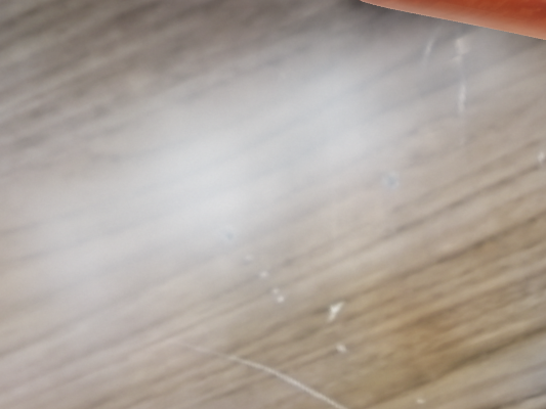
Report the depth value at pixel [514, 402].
The distance from the camera to pixel [514, 402] is 18.4 cm.
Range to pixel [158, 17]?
The distance from the camera to pixel [158, 17] is 14.4 cm.
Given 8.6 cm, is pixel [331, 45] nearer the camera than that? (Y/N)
N
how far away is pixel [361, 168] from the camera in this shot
Measured from the camera, pixel [361, 168] is 15.9 cm away.
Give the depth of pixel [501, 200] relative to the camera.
The range from the camera to pixel [501, 200] is 16.5 cm.
